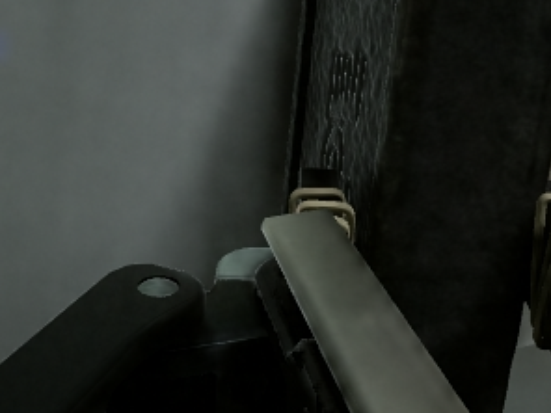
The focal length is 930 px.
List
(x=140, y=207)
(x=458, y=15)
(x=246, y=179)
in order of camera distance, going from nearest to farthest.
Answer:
(x=458, y=15), (x=140, y=207), (x=246, y=179)

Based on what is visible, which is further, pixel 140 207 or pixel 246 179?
pixel 246 179

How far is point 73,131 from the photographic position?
14.9cm

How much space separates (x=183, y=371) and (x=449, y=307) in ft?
0.202

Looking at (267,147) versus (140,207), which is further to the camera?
(267,147)

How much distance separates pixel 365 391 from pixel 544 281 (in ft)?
0.232

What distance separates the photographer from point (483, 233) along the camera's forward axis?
160mm

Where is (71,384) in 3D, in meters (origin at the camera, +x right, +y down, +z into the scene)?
(-0.022, 0.019, 0.100)

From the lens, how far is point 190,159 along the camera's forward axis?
0.174 meters

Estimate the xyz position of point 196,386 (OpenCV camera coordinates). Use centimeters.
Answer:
(-1.0, 2.3, 12.3)

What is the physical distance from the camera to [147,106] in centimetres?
16.1

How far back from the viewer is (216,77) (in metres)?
0.173

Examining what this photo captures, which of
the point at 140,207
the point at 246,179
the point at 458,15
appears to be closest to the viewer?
the point at 458,15

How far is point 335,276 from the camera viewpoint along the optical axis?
0.357 feet

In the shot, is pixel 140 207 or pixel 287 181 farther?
pixel 287 181

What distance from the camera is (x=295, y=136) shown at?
0.192 m

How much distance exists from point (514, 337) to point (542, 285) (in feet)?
0.064

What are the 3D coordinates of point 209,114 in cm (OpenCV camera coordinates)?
(-1.2, -1.7, 17.4)

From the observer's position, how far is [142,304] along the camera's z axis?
11.5 centimetres

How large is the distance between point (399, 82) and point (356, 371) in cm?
6.5

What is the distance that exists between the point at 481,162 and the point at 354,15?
0.034 m

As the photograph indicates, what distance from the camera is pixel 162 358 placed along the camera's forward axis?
0.384ft

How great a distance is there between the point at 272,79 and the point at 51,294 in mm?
63
